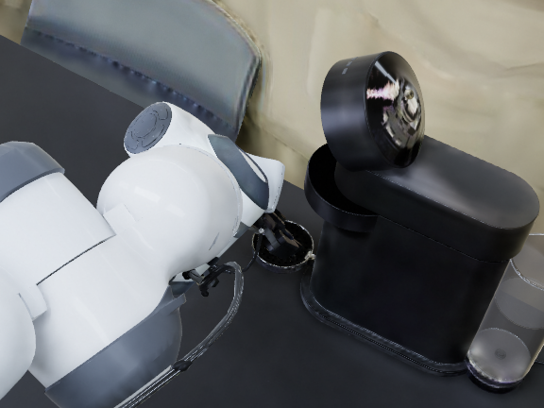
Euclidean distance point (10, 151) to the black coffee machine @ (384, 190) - 0.55 m
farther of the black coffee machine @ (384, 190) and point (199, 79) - point (199, 79)
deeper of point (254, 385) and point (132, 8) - point (132, 8)
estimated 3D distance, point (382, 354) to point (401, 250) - 0.19 m
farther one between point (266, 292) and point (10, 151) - point (266, 292)
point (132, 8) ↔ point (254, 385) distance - 0.81 m
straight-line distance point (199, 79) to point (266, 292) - 0.52 m
